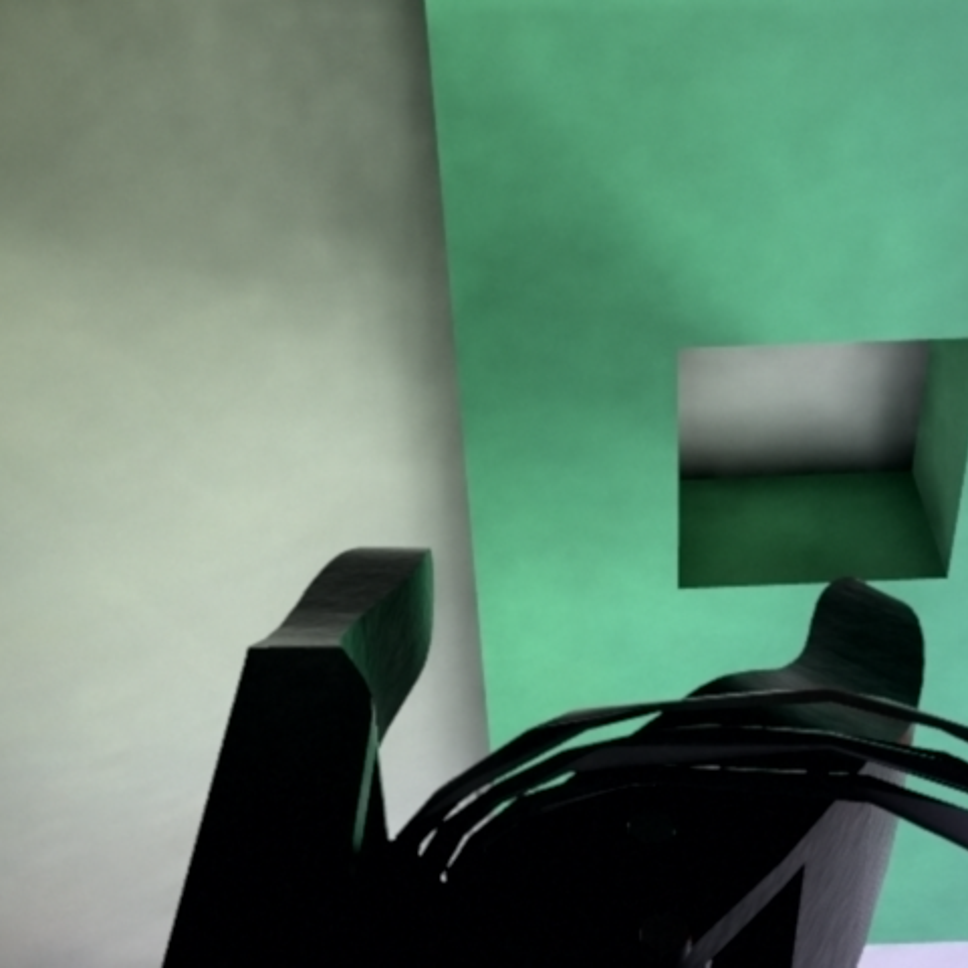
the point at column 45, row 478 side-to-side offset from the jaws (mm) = left 67
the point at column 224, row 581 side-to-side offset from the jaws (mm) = left 47
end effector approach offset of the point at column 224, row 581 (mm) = 35
